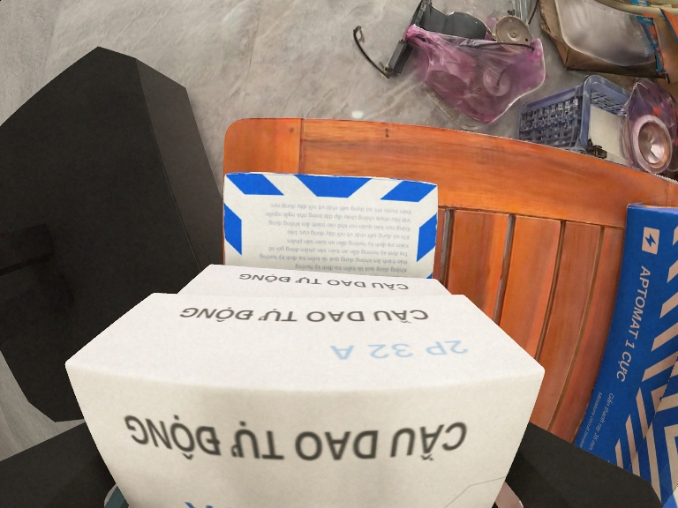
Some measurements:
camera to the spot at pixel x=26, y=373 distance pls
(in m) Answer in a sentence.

From the viewpoint of this photo, the spot at pixel x=26, y=373 is 0.498 meters away.

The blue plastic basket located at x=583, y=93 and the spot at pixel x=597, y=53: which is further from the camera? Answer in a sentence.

Of the blue plastic basket located at x=583, y=93 and the spot at pixel x=597, y=53, the one with the larger depth is the spot at pixel x=597, y=53.

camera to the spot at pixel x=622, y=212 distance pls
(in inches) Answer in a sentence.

The spot at pixel x=622, y=212 lies at roughly 7.9 inches from the camera.

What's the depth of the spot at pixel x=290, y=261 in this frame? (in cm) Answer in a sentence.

The camera is separated from the spot at pixel x=290, y=261 by 12.2 centimeters.

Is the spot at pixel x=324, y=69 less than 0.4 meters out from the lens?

nope

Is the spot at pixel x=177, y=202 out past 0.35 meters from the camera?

yep

